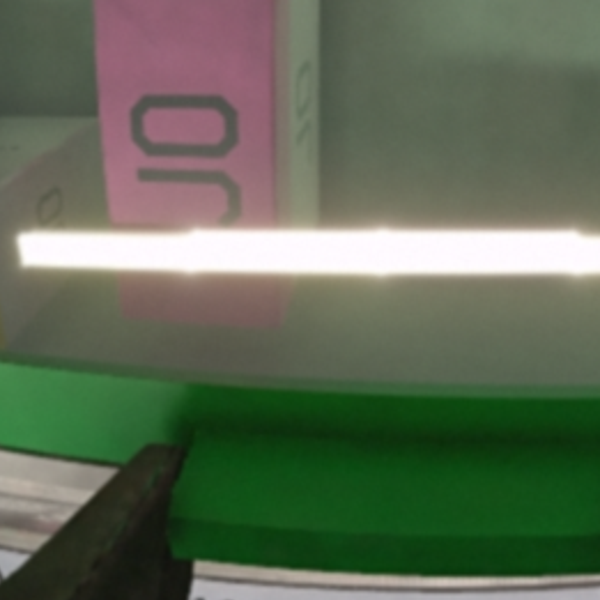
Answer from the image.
Depth reading at pixel [63, 470]?
Around 11.8 cm
please estimate depth for pixel [375, 564]
Around 9.2 cm
Give the depth of pixel [454, 401] relative to the camera.
Around 10.1 cm
Identify the one closer to the camera: pixel [396, 474] or pixel [24, 472].
Pixel [396, 474]
What is the depth value of pixel [141, 509]?
Around 8.8 cm
What's the straight distance from pixel [396, 474] over to pixel [63, 470]?
Around 5.4 cm
Pixel [329, 541] is how far from the camera?
Around 9.1 cm
